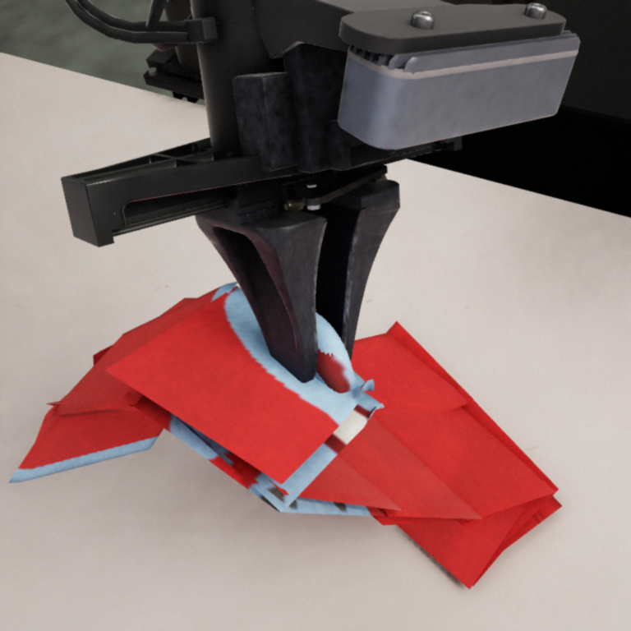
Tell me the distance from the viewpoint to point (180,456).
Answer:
53.3 cm.
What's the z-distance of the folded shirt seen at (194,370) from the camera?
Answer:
28.7 cm.
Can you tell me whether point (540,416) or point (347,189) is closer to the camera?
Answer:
Point (347,189).
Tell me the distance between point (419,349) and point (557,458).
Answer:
11.8 cm.
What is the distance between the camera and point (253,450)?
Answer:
25.6 cm.
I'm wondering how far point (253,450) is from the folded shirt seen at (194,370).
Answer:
4.8 cm.
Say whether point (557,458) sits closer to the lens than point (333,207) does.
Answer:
No.
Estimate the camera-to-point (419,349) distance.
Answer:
50.4 cm.
